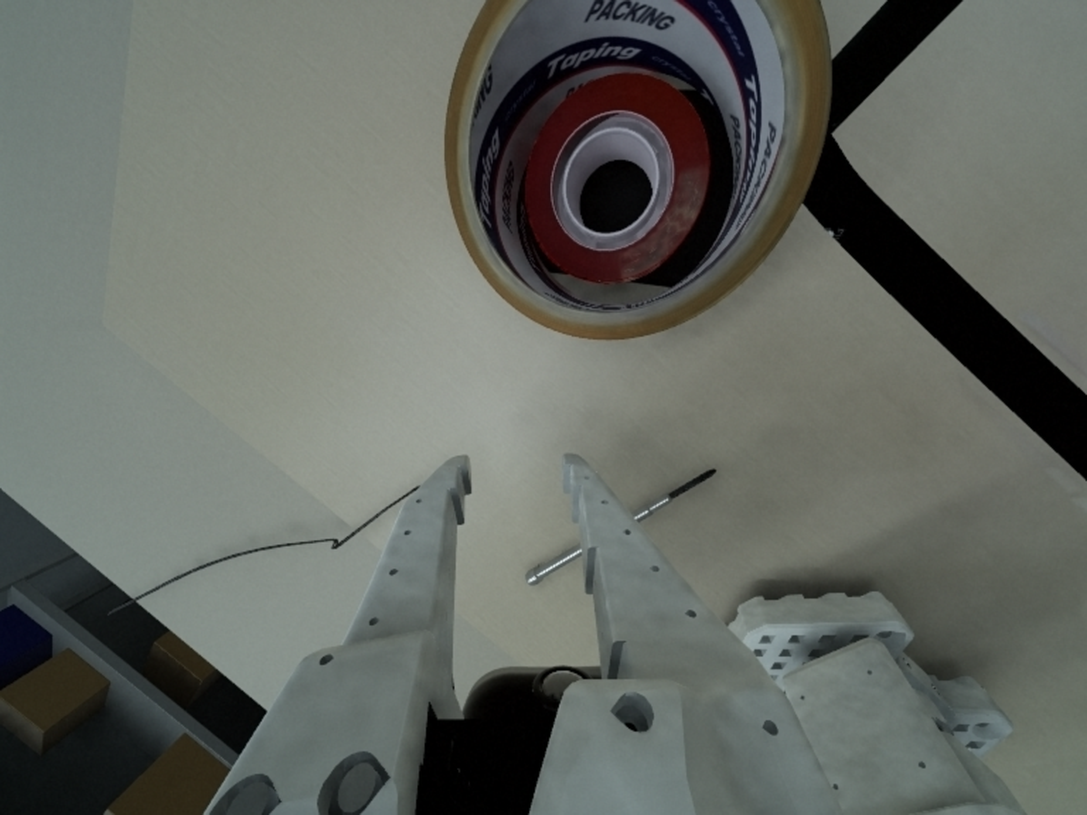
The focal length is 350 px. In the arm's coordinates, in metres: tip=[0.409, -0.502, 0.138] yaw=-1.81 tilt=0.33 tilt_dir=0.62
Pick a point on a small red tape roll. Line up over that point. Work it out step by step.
Small red tape roll: at (647, 119)
Where the gripper would land: (561, 398)
Error right in the picture ~ 0.030 m
Error up in the picture ~ 0.096 m
Picture right, in the arm's axes = (cos(yaw), sin(yaw)) = (cos(-1.81), sin(-1.81)) = (-0.237, -0.972)
Picture up, in the arm's axes = (-sin(yaw), cos(yaw)) = (0.972, -0.237)
Move = error right * picture right + error up * picture up = 0.030 * (-0.237, -0.972) + 0.096 * (0.972, -0.237) = (0.086, -0.052) m
Goal = tip + move = (0.409, -0.502) + (0.086, -0.052) = (0.495, -0.554) m
Length of the move = sqrt(0.086**2 + (-0.052)**2) = 0.100 m
Lined up before moving (within 0.02 m)? 0.100 >= 0.02, so no
